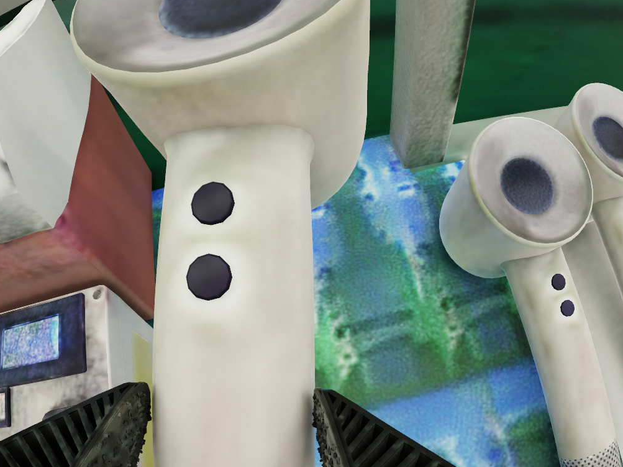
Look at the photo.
Work out how far the grey metal post seen at <437, 54> is from the camera's viewpoint. (Unit: inches) Reply in plain English. Answer: The grey metal post seen at <437, 54> is at a depth of 9.8 inches.
Less than 4 inches between the lens and pixel <570, 378>? Answer: no
Estimate the camera's range to pixel <220, 10>. (Unit: inches) Reply in plain English. Answer: Pixel <220, 10> sits 3.6 inches from the camera.
I need to know: is pixel <189, 47> over 2 inches from the camera? Answer: yes
Estimate how far from the lens pixel <438, 390> is. (Unit: inches) Reply in plain English. Answer: Pixel <438, 390> is at a depth of 9.8 inches.
Quick one: depth of pixel <587, 267>? (Unit: inches) Reply in plain English. Answer: The range from the camera to pixel <587, 267> is 11.0 inches.
Pixel <527, 212> and pixel <91, 92>: how much farther off is the second one? (Unit: inches) Reply in plain English. Answer: In this image, pixel <91, 92> is behind pixel <527, 212> by roughly 2.2 inches.
